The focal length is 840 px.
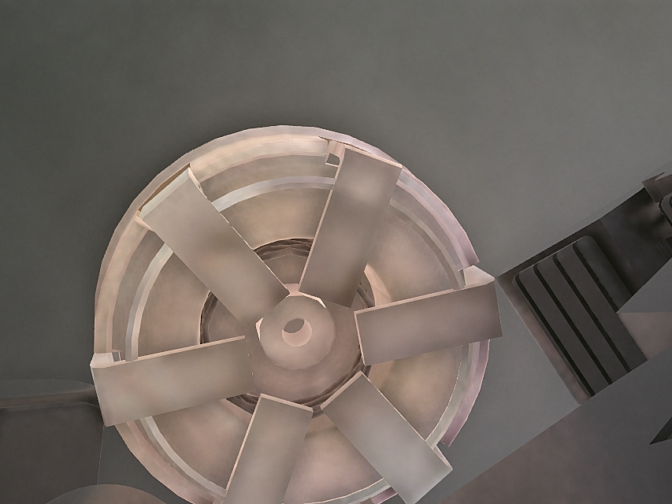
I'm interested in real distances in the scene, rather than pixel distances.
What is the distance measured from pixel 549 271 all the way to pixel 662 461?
0.098 metres

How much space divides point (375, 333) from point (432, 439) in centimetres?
1.9

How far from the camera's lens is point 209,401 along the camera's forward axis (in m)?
0.120

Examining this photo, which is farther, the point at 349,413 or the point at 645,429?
the point at 349,413

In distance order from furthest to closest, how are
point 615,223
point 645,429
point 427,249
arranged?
point 427,249
point 615,223
point 645,429

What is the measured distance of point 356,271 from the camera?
121 millimetres

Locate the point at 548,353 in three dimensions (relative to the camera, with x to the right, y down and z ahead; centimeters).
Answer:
(3.2, 1.5, 12.4)

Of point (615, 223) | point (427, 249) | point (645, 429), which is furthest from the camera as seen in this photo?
point (427, 249)

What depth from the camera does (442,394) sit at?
13.5cm

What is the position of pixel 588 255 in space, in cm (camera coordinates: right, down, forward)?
(3.3, 0.0, 11.0)

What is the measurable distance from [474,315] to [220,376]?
3.8 cm

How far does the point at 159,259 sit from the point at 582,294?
5.8 centimetres

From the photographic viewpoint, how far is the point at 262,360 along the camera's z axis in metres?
0.143

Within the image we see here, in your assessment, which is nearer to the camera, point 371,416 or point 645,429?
point 645,429

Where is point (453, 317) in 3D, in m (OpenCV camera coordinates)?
(0.017, 0.010, 0.124)

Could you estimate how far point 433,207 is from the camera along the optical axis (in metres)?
0.128

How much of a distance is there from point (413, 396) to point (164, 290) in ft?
0.140

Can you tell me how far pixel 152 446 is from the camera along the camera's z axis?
12.9 cm

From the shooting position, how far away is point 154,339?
0.414ft

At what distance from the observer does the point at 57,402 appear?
118 millimetres

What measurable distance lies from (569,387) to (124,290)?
0.068m

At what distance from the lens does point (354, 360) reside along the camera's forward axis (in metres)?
0.142

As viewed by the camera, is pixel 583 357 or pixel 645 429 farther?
pixel 583 357
